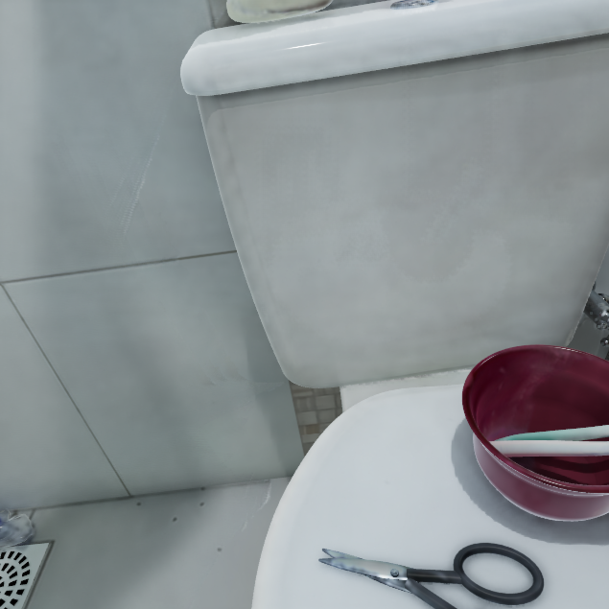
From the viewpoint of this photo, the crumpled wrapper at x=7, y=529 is 84.7 cm away.
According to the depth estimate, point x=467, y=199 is 38.7 cm from the camera.
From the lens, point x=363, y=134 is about 34.9 cm away.
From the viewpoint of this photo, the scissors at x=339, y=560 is 33.5 cm away.
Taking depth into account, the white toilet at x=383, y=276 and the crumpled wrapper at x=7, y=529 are 89.2 cm apart.
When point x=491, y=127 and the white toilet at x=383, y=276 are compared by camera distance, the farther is the white toilet at x=383, y=276.
